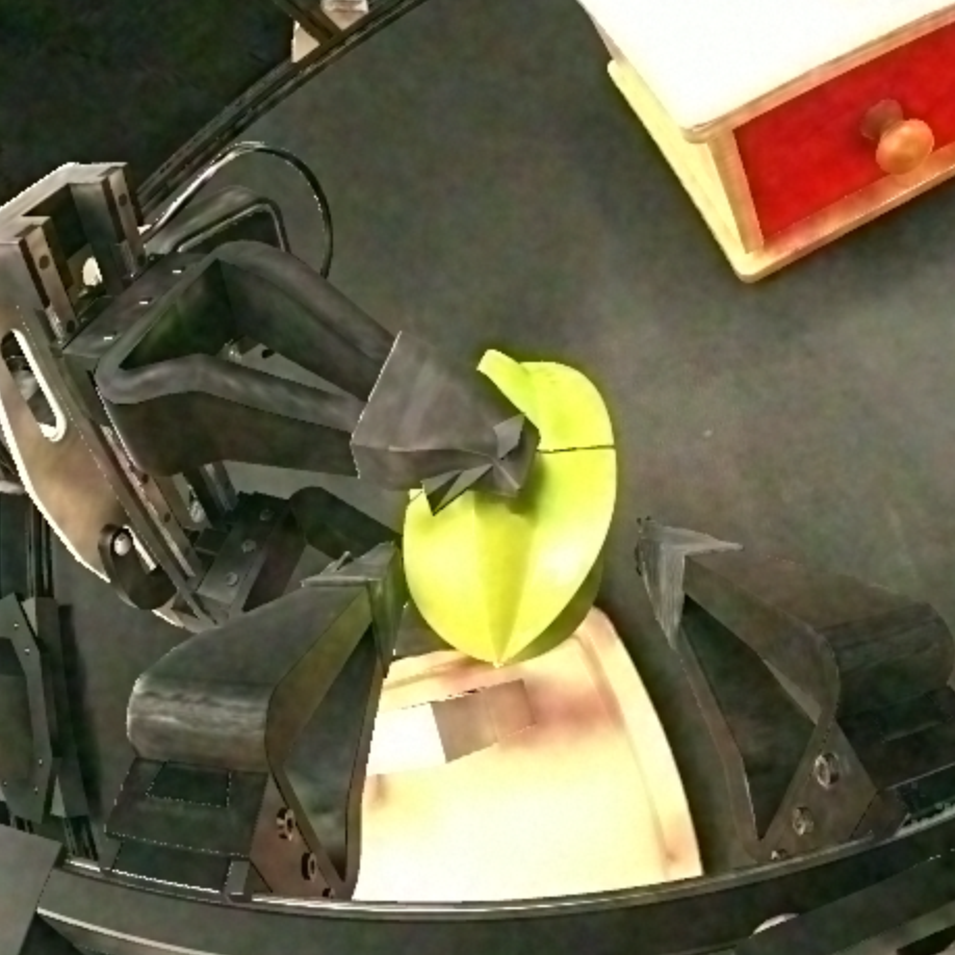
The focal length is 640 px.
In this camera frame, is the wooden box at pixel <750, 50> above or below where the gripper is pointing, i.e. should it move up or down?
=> up
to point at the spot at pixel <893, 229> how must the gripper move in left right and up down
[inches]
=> 6.6 to the right and 2.5 up
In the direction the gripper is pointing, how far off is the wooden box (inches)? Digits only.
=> 2.4
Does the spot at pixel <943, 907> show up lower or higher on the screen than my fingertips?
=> lower
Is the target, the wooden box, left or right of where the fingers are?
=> right
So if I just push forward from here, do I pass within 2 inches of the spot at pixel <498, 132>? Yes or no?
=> no
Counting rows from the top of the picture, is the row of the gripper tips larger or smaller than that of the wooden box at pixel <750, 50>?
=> larger
